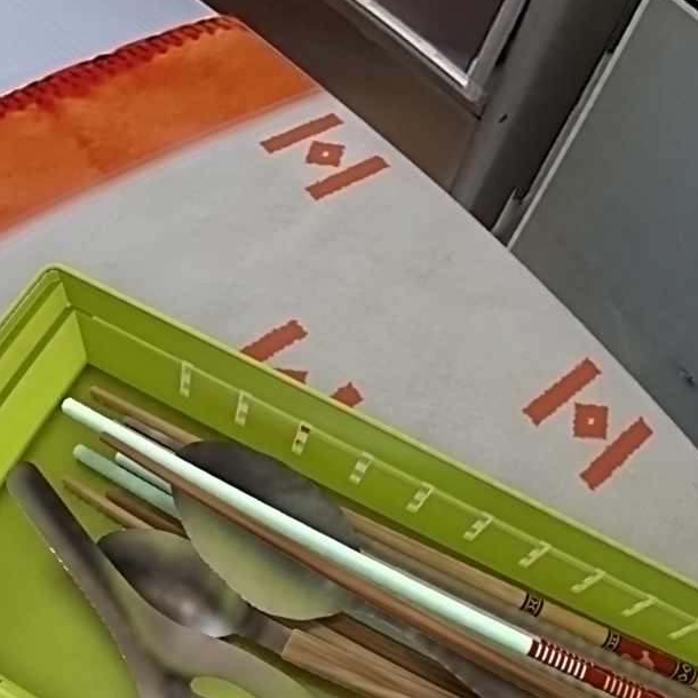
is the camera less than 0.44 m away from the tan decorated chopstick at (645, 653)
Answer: Yes
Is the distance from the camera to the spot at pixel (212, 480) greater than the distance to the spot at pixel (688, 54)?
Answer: No
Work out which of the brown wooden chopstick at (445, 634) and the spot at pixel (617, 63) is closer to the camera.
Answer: The brown wooden chopstick at (445, 634)
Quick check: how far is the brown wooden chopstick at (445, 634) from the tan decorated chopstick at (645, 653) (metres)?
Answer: About 0.080 m
